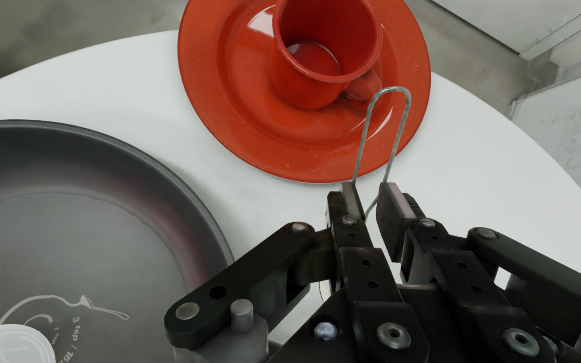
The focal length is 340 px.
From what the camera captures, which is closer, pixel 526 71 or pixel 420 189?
pixel 420 189

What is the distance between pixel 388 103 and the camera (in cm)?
35.3

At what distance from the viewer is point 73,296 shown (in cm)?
27.1

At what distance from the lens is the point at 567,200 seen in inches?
15.37

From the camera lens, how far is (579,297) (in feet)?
0.293

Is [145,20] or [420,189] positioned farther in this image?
[145,20]

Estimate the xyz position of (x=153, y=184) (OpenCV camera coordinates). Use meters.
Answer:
(-0.110, 0.002, 0.272)

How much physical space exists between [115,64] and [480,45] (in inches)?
57.45

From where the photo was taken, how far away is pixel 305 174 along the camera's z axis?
0.310 m

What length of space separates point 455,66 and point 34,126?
4.621 feet

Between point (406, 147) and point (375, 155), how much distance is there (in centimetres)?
5.6

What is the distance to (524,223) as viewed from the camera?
0.373m

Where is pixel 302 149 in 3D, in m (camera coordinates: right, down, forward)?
(0.012, -0.031, 0.323)

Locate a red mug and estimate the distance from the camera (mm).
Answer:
(300, 63), 346 mm

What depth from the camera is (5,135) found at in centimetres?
24.4

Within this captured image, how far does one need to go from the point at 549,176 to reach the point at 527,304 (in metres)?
0.373

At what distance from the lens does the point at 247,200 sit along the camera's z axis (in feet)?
1.047
